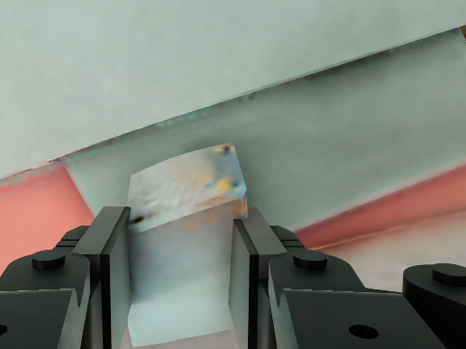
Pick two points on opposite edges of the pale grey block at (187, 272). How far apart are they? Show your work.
Actual span ≈ 4.4 cm
Edge pixels: (186, 153), (188, 337)
Apparent span = √((188 - 186)² + (337 - 153)²) = 184 px
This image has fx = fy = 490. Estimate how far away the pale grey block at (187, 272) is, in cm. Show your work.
Depth = focal length × actual span / apparent span = 490 × 4.4 / 184 = 11.7 cm
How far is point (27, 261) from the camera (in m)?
0.074
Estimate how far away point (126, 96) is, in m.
0.124
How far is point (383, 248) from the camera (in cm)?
15.0
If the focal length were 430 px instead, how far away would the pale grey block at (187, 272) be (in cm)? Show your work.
Depth = focal length × actual span / apparent span = 430 × 4.4 / 184 = 10.3 cm
